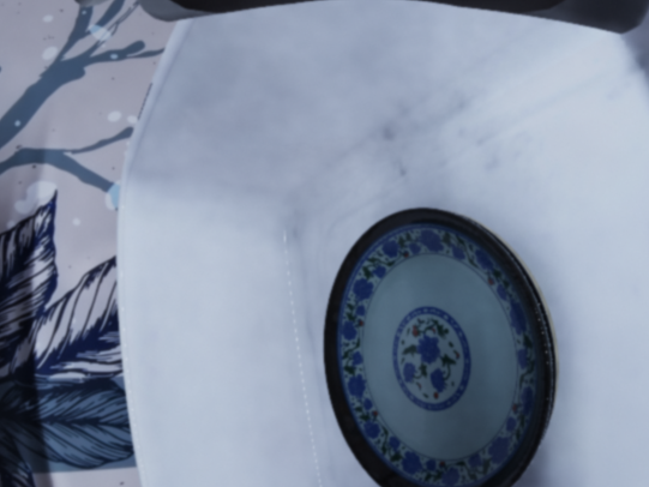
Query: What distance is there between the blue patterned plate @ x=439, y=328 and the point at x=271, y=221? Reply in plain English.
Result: Taking depth into account, the blue patterned plate @ x=439, y=328 and the point at x=271, y=221 are 18.3 centimeters apart.
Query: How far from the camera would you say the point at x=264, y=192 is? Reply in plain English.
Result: In camera coordinates, the point at x=264, y=192 has a depth of 30.6 centimeters.
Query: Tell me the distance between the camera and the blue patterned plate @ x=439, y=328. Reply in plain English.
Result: Measured from the camera, the blue patterned plate @ x=439, y=328 is 18.5 centimeters away.
